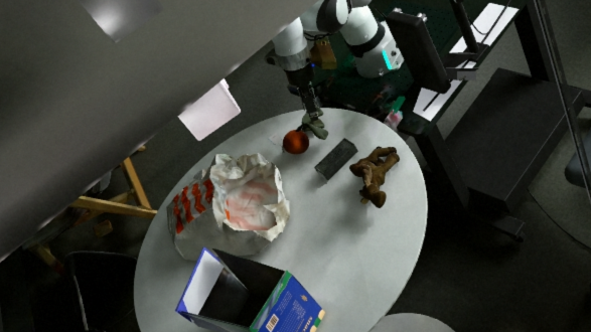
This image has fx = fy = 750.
Question: So how far away from us is the crumpled white bag at 236,230 in this picture?
Answer: The camera depth at the crumpled white bag at 236,230 is 2.05 metres.

Question: i need the depth for the dark grey rectangular block at 333,167
Answer: The dark grey rectangular block at 333,167 sits 2.10 metres from the camera.

Question: Distance of the point at 551,98 from the lens?
Answer: The camera is separated from the point at 551,98 by 3.06 metres.

Question: What depth would a depth sensor at the camera report for the brown toy at 366,169?
Answer: Seen from the camera, the brown toy at 366,169 lies at a depth of 1.95 metres.

Question: Camera distance of the round orange-red produce at 292,143?
Answer: The round orange-red produce at 292,143 lies at roughly 2.17 metres from the camera.

Question: Which one's nearer, the point at 568,240 or the point at 117,279?
Answer: In the depth comparison of the point at 568,240 and the point at 117,279, the closer one is the point at 568,240.

Question: Check if the point at 493,266 is closer to camera than the point at 396,62.
Answer: no

